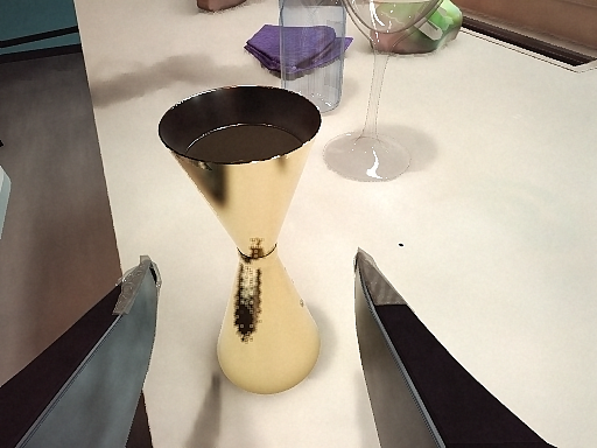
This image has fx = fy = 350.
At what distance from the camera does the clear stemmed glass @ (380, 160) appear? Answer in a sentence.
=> From the viewpoint of this photo, the clear stemmed glass @ (380, 160) is 28.6 centimetres away.
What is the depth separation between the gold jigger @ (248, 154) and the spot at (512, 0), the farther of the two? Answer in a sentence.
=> The distance from the camera to the spot at (512, 0) exceeds that to the gold jigger @ (248, 154) by 48.0 centimetres.
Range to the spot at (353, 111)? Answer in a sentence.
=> Relative to the camera, the spot at (353, 111) sits at a depth of 36.4 centimetres.
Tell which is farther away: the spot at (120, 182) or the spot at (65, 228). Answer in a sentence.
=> Given the spot at (120, 182) and the spot at (65, 228), the farther one from the lens is the spot at (65, 228).
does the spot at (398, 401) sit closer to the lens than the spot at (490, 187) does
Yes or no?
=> Yes.
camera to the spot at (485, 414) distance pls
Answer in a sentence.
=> The spot at (485, 414) has a depth from the camera of 6.0 centimetres.
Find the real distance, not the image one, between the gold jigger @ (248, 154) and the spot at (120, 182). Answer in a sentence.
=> The distance from the gold jigger @ (248, 154) to the spot at (120, 182) is 21.5 centimetres.
